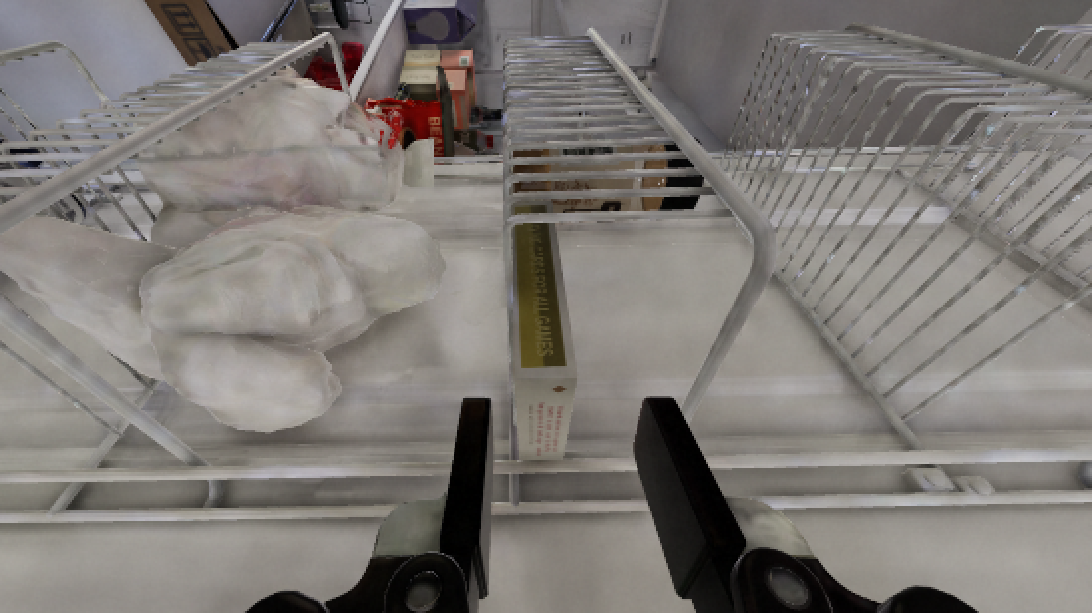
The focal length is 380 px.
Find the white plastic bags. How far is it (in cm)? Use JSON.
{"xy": [255, 319], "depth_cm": 16.3}
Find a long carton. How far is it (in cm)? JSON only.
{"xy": [542, 391], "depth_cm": 10.9}
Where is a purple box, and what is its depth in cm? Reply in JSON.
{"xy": [458, 14], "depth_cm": 92.5}
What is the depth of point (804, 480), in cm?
16.8
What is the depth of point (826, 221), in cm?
32.7
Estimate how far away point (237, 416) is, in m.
0.166
